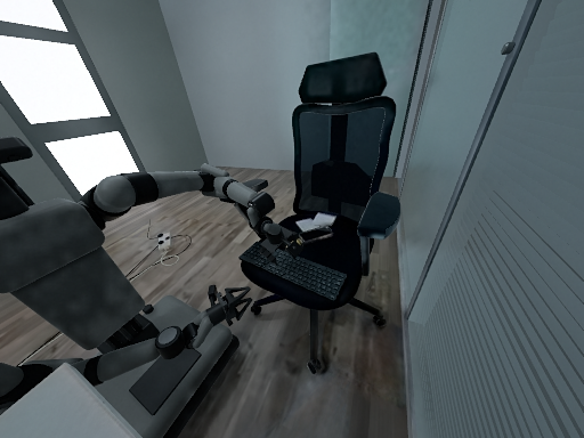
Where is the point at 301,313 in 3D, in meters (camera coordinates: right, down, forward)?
(0.055, 0.536, 1.116)

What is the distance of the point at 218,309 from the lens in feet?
1.979

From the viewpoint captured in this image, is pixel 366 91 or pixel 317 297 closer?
pixel 317 297

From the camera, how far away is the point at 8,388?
390mm

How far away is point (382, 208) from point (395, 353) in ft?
2.525

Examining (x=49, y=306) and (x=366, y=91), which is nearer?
(x=49, y=306)

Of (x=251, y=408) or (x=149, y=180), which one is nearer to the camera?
(x=149, y=180)

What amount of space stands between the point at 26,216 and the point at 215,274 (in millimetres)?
1091

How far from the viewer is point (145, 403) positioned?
0.659 m

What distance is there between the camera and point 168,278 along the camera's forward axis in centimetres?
141.7

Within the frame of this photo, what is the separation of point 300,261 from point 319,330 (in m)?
0.477

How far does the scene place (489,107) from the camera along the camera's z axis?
495 millimetres

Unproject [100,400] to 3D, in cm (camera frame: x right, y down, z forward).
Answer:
(-22.8, 21.7, 23.4)

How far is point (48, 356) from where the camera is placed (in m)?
1.022

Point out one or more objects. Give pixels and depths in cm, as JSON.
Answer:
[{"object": "white notebook", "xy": [329, 220], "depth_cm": 102.3}, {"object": "office chair", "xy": [334, 165], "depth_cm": 96.8}]

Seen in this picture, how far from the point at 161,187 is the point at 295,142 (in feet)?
2.199

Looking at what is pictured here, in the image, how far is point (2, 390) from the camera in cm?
38.4

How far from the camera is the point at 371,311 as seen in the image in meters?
0.988
